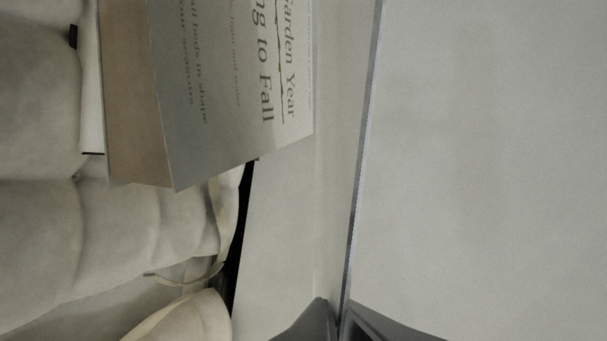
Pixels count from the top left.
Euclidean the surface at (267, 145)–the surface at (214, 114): 6.1 centimetres
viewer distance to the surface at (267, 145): 22.4 centimetres
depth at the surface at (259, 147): 21.3 centimetres
